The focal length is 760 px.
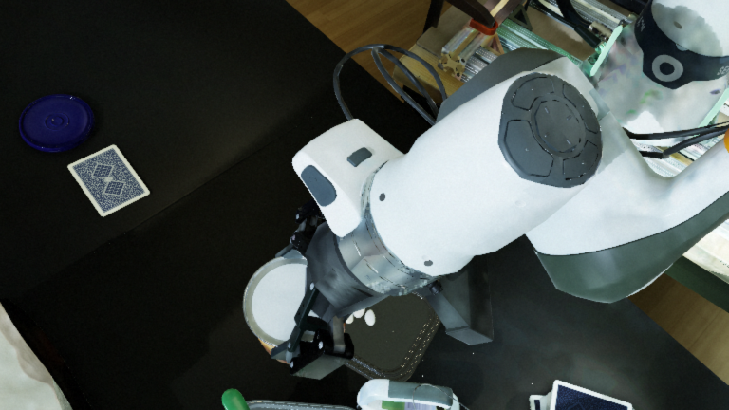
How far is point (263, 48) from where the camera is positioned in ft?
3.49

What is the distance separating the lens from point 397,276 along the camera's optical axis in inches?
19.80

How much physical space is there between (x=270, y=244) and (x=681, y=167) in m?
0.51

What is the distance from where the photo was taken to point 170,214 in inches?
35.30

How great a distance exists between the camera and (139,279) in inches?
33.28

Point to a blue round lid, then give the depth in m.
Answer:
(51, 116), 0.945 m

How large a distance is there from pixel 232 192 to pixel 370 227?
0.47 meters

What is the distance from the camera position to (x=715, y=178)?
454 mm

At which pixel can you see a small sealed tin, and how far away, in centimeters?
(252, 323), 65.9 centimeters

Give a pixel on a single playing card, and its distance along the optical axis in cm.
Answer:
(114, 190), 90.2 cm

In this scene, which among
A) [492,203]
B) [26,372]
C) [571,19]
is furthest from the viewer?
[571,19]

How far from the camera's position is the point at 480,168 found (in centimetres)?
41.4

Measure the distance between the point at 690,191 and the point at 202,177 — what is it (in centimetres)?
61.5

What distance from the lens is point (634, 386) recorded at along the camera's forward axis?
85.5cm

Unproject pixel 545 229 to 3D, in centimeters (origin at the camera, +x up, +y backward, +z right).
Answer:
(-1.6, -50.5, 12.1)

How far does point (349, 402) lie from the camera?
800 millimetres

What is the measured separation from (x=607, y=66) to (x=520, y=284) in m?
0.29

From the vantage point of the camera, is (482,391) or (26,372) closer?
(26,372)

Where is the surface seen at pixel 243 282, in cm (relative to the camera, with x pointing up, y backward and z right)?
(-8.8, -86.1, -13.8)

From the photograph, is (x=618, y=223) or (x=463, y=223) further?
(x=618, y=223)
